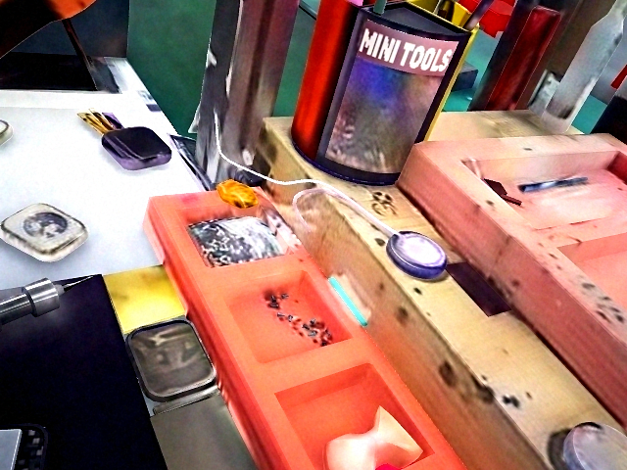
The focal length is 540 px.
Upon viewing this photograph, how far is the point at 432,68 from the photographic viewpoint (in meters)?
0.314

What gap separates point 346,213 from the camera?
13.20 inches

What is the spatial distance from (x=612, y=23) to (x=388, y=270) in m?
0.348

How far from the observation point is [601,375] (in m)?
0.259

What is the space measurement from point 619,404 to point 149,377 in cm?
23.1

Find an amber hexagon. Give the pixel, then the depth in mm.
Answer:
(232, 196), 377 mm

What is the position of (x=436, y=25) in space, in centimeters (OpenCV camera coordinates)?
(7.3, -12.4, 31.9)

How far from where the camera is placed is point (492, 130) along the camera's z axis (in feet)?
1.640

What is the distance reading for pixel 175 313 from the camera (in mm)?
320

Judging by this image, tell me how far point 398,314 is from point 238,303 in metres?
0.098

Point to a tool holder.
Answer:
[358,97]

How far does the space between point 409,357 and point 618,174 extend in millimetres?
272

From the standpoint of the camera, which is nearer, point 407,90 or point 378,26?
point 378,26

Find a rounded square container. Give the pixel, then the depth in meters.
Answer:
(155, 350), 0.296 meters

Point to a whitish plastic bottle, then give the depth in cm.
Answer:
(587, 71), 49.7 cm

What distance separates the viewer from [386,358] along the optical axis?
1.019ft

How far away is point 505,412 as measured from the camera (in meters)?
0.245

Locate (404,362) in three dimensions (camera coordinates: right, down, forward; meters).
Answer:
(0.050, 0.071, 0.299)

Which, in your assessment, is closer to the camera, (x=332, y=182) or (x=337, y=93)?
(x=337, y=93)

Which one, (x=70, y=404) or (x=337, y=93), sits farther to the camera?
(x=337, y=93)

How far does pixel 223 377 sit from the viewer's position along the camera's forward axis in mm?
286
